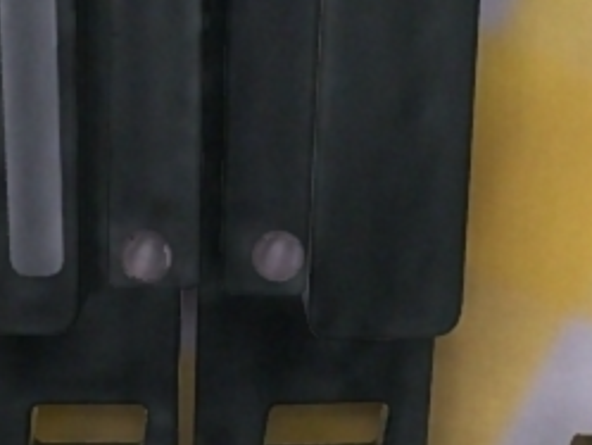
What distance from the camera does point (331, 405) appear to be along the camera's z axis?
6.69 inches

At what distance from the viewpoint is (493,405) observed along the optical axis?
17.1 cm

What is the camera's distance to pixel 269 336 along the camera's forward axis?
160mm

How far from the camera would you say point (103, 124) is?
15.3 centimetres

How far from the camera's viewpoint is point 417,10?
142mm

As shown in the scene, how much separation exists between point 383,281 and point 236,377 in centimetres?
2.6

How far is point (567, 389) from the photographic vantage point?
6.73 inches

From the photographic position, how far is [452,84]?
0.144 meters

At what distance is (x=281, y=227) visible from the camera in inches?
5.91

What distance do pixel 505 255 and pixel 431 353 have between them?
0.017m

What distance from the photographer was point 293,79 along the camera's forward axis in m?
0.146

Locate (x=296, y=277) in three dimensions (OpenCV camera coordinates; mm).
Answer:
(0, 7, 152)

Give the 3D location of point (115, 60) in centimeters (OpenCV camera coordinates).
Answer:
(-2.1, -1.9, 14.6)

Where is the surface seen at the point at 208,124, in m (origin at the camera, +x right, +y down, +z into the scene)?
(-0.011, -0.012, 0.154)
